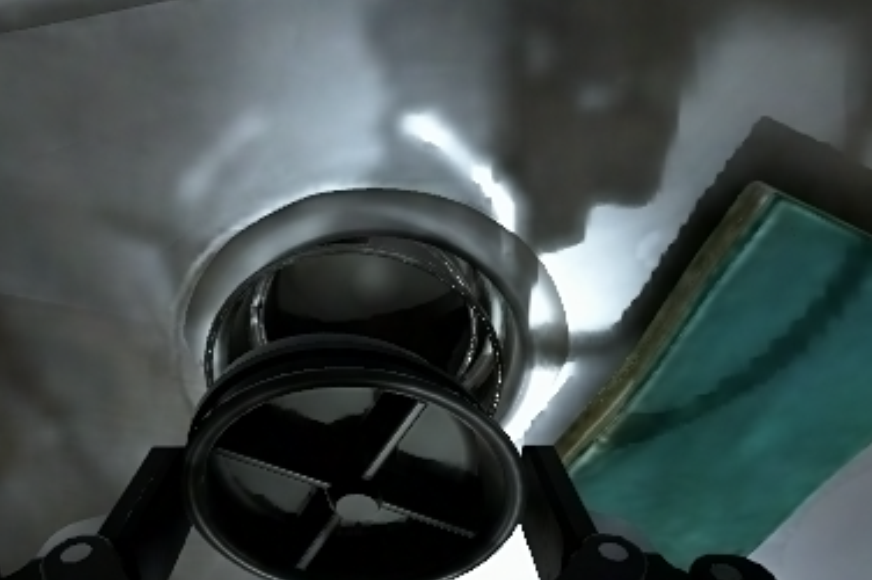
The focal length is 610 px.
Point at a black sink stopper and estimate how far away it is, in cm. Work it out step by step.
Pixel: (304, 474)
Opposite edges: (188, 427), (523, 511)
Span in pixels = sqrt((523 - 188)^2 + (511 - 427)^2) = 345 px
Actual span ≈ 8.1 cm
Depth = focal length * actual span / span in pixels = 610 * 8.1 / 345 = 14.3 cm
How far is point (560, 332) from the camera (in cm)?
17.7
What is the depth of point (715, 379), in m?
0.159
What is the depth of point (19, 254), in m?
0.164
